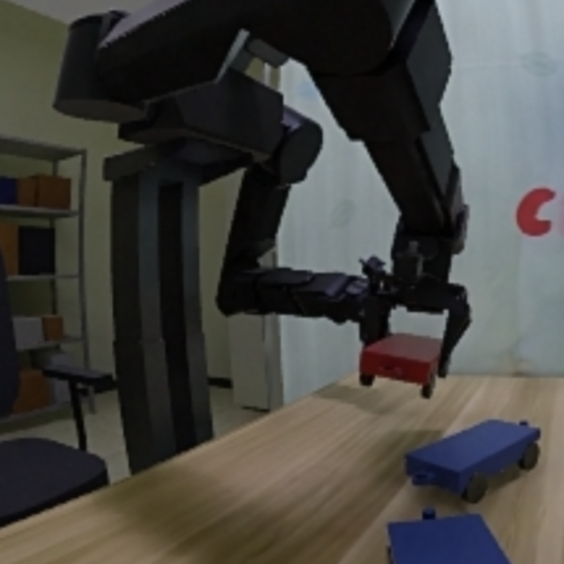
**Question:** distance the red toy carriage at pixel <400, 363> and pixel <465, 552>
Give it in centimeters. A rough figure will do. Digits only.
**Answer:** 22

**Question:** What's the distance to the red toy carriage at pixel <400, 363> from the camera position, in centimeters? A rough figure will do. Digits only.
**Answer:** 48

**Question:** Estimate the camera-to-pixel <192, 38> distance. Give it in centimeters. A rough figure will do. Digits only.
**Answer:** 36

